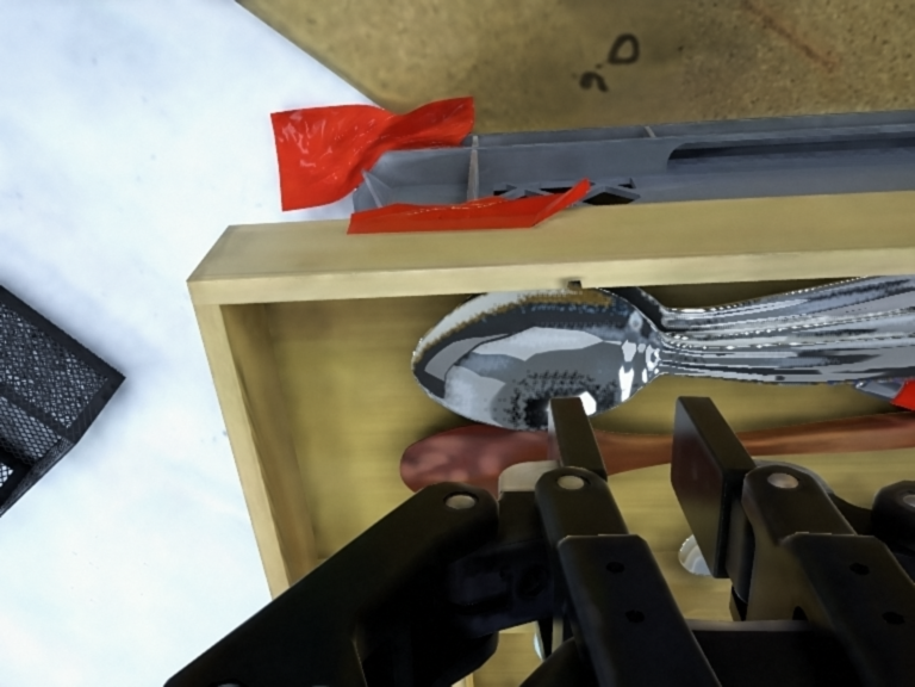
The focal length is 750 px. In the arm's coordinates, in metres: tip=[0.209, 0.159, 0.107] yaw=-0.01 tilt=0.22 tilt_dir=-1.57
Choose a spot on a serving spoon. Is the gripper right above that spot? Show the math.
Serving spoon: pixel (515, 345)
Spot straight below the gripper: (589, 292)
Gap right in the picture ≈ -0.022 m
Gap up in the picture ≈ -0.024 m
Picture right, in the arm's axes = (cos(yaw), sin(yaw)) = (cos(-0.01), sin(-0.01)) = (1.000, -0.010)
Picture up, in the arm's axes = (-sin(yaw), cos(yaw)) = (0.010, 1.000)
Move = gap right * picture right + gap up * picture up = -0.022 * (1.000, -0.010) + (-0.024) * (0.010, 1.000) = (-0.022, -0.024) m
Goal = tip + move = (0.209, 0.159) + (-0.022, -0.024) = (0.187, 0.135) m
Length of the move = sqrt((-0.022)^2 + (-0.024)^2) = 0.033 m
Lined up (within 0.02 m)? 0.033 >= 0.02, so no
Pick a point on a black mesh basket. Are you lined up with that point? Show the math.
Black mesh basket: pixel (22, 483)
Spot straight below the gripper: (589, 292)
Gap right in the picture ≈ -0.300 m
Gap up in the picture ≈ -0.182 m
Picture right, in the arm's axes = (cos(yaw), sin(yaw)) = (cos(-0.01), sin(-0.01)) = (1.000, -0.010)
Picture up, in the arm's axes = (-sin(yaw), cos(yaw)) = (0.010, 1.000)
Move = gap right * picture right + gap up * picture up = -0.300 * (1.000, -0.010) + (-0.182) * (0.010, 1.000) = (-0.302, -0.179) m
Goal = tip + move = (0.209, 0.159) + (-0.302, -0.179) = (-0.093, -0.020) m
Length of the move = sqrt((-0.302)^2 + (-0.179)^2) = 0.351 m
Lined up (within 0.02 m)? 0.351 >= 0.02, so no
